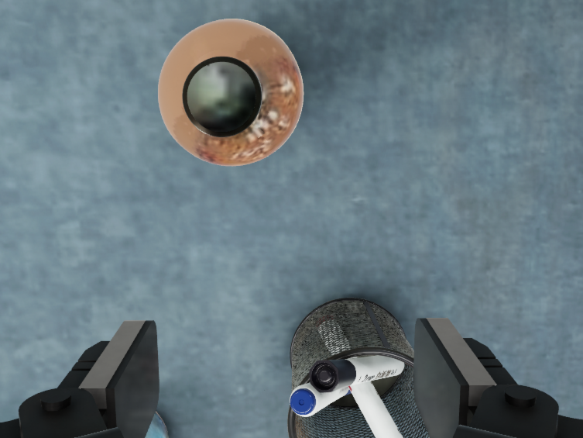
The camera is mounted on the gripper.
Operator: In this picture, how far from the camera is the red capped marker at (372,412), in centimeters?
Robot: 38.4 centimeters
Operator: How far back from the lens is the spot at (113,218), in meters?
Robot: 0.433 meters
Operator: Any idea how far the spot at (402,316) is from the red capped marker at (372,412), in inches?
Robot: 3.5 inches
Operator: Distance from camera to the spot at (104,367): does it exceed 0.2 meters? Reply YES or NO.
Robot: NO
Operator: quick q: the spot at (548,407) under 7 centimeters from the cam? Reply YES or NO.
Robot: NO
